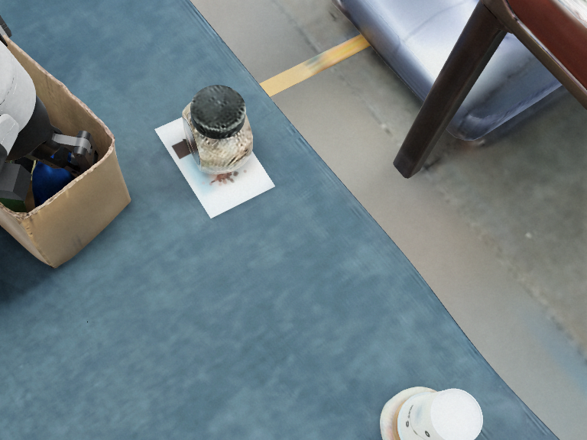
Check if the point at (223,8) is closer to camera than the point at (533,391). Yes or no? -> No.
What distance is the glass jar at (206,157) from the camera at? -> 0.80 meters.
Camera-to-point at (322,99) range? -> 1.81 meters.
Calculate the distance from the glass jar at (206,157) to the point at (516,347). -> 1.10 meters.
Which one is deeper in the image, the point at (516,347) or the point at (403,418)? -> The point at (516,347).
Need the farther of the point at (105,241) and the point at (578,211) from the camera. -> The point at (578,211).
